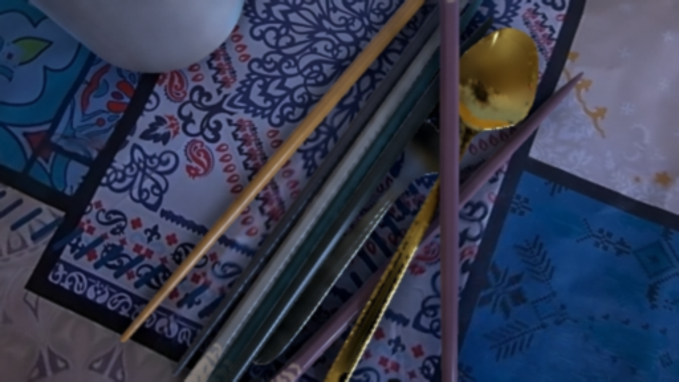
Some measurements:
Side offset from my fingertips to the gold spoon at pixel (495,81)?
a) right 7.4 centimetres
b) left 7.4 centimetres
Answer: a)
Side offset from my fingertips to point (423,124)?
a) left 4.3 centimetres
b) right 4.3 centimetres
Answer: b)
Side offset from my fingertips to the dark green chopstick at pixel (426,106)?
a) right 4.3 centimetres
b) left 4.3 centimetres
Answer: a)
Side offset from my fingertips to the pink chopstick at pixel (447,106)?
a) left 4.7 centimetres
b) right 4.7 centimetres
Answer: b)
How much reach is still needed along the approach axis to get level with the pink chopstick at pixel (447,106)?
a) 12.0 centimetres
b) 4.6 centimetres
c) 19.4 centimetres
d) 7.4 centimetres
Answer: d)
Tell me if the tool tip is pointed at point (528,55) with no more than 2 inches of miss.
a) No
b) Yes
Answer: a)
